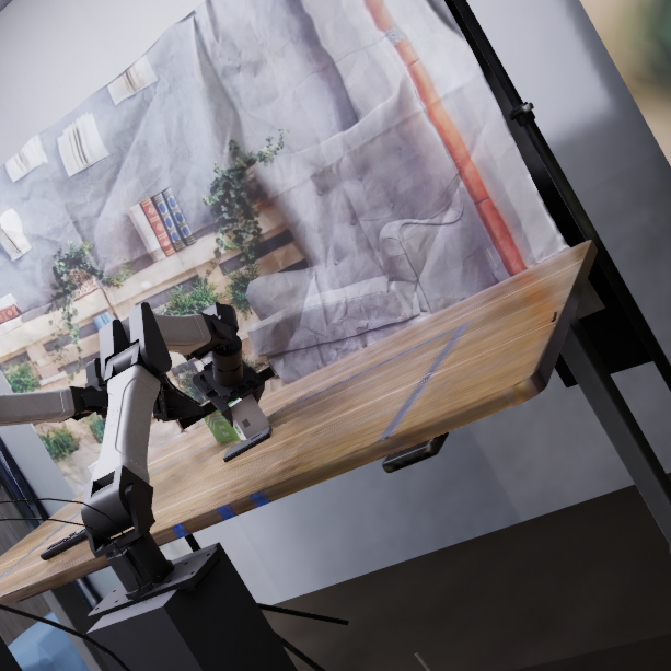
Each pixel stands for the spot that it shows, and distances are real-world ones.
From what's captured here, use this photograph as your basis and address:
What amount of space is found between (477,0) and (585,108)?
0.43 meters

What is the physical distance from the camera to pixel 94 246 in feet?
6.97

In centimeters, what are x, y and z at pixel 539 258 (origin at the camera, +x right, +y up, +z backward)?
(41.7, 15.8, -174.0)

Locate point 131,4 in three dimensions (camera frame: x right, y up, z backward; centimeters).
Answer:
(-68.3, 111.0, -276.6)

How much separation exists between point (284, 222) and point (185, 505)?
0.76 meters

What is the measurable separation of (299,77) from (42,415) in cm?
88.1

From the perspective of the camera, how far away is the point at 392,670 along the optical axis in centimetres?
238.8

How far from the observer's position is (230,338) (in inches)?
60.55

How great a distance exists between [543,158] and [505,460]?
4.367 feet

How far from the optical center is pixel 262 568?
3264 millimetres

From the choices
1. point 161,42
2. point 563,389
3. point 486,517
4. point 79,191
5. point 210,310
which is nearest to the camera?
point 210,310

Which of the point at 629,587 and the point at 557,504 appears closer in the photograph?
the point at 629,587

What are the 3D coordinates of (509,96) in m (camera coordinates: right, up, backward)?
(0.343, 0.470, -1.656)

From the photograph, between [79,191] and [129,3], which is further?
[129,3]

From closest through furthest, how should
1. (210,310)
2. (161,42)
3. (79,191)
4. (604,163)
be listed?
(210,310)
(161,42)
(79,191)
(604,163)

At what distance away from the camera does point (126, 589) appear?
107.9 cm

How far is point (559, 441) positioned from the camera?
8.773 feet

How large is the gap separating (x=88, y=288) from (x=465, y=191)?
1030 mm

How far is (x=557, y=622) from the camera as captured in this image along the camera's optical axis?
7.143 feet

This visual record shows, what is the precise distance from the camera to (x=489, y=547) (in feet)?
9.04

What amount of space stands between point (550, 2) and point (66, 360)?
5.443 ft

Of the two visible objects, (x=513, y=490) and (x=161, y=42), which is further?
(x=513, y=490)

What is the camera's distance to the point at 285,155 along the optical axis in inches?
74.67
